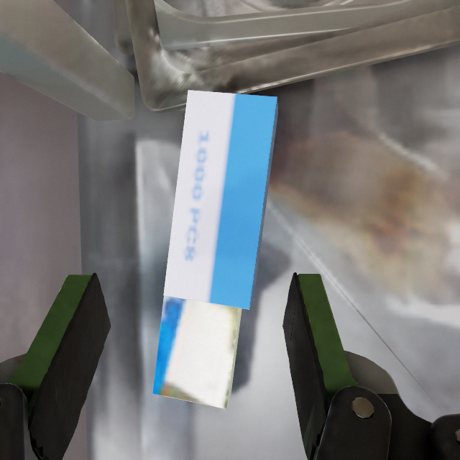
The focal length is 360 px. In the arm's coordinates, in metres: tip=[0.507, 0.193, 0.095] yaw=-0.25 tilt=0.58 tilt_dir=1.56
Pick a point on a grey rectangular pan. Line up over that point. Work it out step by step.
Grey rectangular pan: at (257, 29)
Going straight down, the gripper lands at: (213, 277)
Offset right in the picture ≈ 0.016 m
Offset up in the picture ≈ 0.111 m
Picture right, in the arm's axes = (cos(yaw), sin(yaw)) = (cos(-0.25), sin(-0.25)) = (0.969, -0.247)
Picture up, in the arm's axes = (-sin(yaw), cos(yaw)) = (0.247, 0.969)
Move = offset right × picture right + offset up × picture up = 0.016 × (0.969, -0.247) + 0.111 × (0.247, 0.969) = (0.043, 0.104) m
Goal = tip + move = (0.507, 0.193) + (0.043, 0.104) = (0.550, 0.297) m
Length of the move = √(0.043² + 0.104²) = 0.113 m
Lined up to begin with (within 0.02 m)? 0.113 ≥ 0.02, so no
